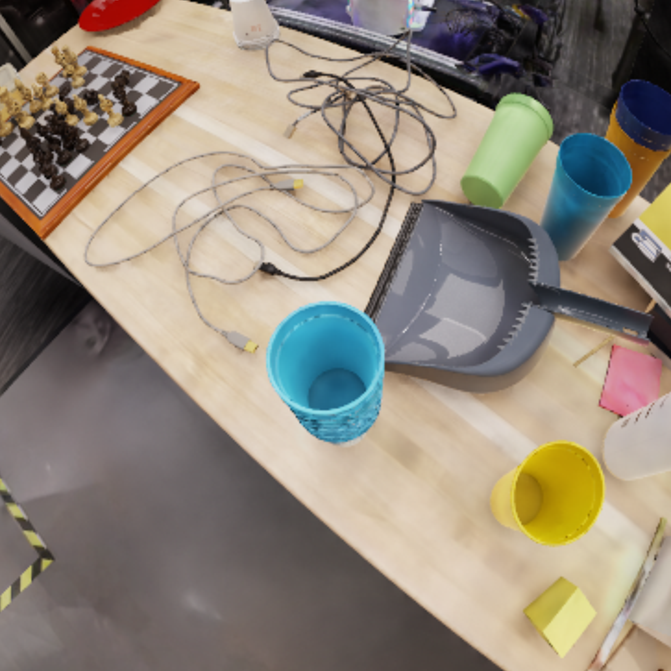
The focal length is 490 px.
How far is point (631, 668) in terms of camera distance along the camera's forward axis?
393 millimetres

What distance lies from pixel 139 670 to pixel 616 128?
178.1 centimetres

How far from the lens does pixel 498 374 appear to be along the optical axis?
0.460m

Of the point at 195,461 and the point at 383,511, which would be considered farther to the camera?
the point at 195,461

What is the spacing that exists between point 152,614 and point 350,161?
4.733 feet

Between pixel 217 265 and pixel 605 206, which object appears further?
pixel 217 265

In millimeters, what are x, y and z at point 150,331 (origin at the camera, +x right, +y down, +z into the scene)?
(-233, -3, 583)

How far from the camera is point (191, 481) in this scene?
1466mm

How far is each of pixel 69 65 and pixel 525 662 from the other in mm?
1155

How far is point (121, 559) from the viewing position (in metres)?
1.378

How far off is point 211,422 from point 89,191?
100.1 cm

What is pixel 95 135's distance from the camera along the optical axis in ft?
2.305

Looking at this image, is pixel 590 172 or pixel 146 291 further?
pixel 146 291

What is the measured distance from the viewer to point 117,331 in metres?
1.688

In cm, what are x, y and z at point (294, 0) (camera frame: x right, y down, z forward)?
(-6.3, -80.6, 98.1)

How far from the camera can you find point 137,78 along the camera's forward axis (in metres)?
0.748

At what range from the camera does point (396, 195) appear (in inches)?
24.57
